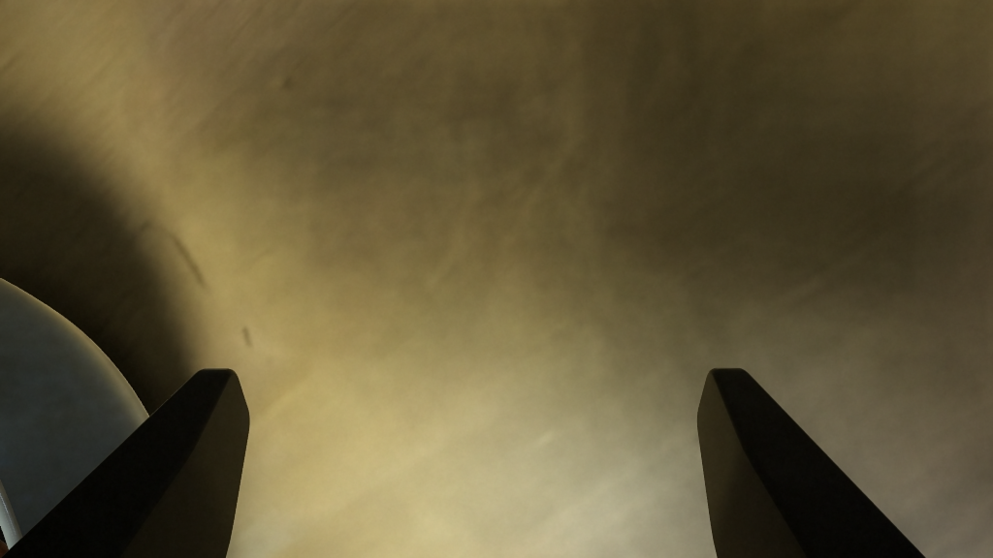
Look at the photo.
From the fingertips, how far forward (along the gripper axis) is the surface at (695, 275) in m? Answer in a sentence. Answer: The remaining forward travel before the fingers are even with the surface at (695, 275) is 0.07 metres.
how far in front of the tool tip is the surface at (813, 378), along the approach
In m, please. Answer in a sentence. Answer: The remaining forward travel before the fingers are even with the surface at (813, 378) is 0.05 metres.
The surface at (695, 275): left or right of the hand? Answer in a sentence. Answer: Relative to the gripper, the surface at (695, 275) is on the right.
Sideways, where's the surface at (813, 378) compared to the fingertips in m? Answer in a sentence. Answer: The TCP must translate sideways to align with the surface at (813, 378), by 0.07 metres to the right.
